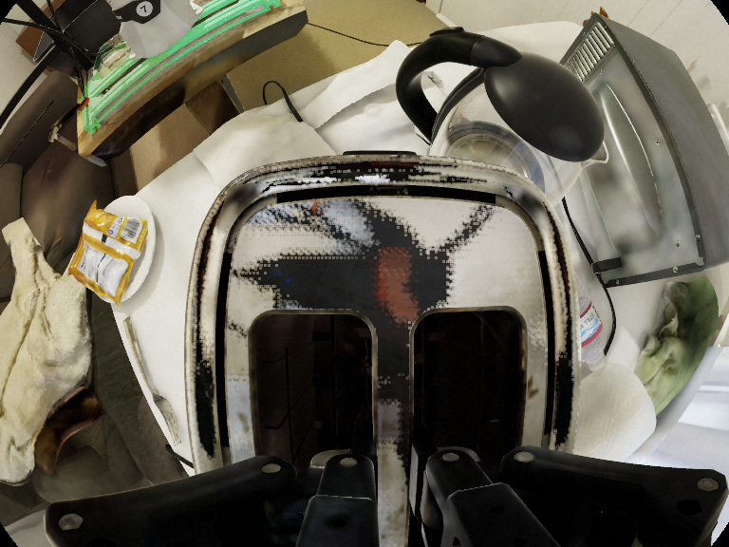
Input: depth from camera for the orange snack bag at (x=126, y=239)
In metres, please. Format: JSON
Output: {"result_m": 0.364}
Input: depth from camera for the silver fork at (x=166, y=405)
In metres, please. Format: JSON
Output: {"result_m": 0.345}
Input: depth from camera for the green towel at (x=698, y=301)
In metres, please. Format: JSON
Output: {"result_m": 0.318}
Input: depth from camera for the white plate at (x=133, y=210)
In metres, please. Format: JSON
Output: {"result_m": 0.380}
Input: depth from camera for pixel (x=279, y=73)
In metres, please. Format: JSON
Output: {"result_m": 1.265}
Input: depth from camera for the glass electric kettle at (x=517, y=98)
In metres, please. Format: JSON
Output: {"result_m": 0.174}
Input: Determine whether pixel (x=246, y=84) or pixel (x=413, y=482) is closer to the camera. Format: JSON
Output: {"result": "pixel (x=413, y=482)"}
